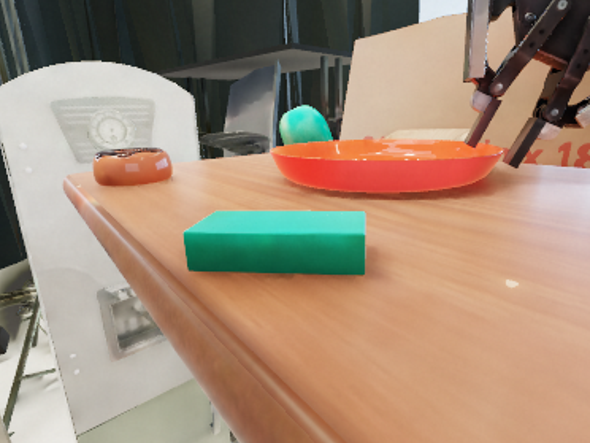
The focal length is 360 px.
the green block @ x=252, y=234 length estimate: 0.060 metres
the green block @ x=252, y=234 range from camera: 0.117 metres
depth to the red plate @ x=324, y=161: 0.224 metres
